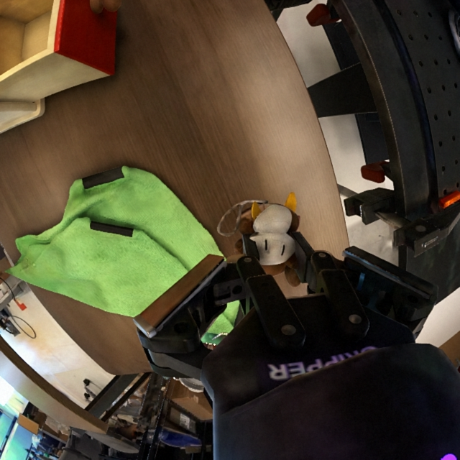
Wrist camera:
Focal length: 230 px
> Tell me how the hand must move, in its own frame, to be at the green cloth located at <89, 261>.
left by 18.8 centimetres, down by 4.5 centimetres, forward by 5.0 centimetres
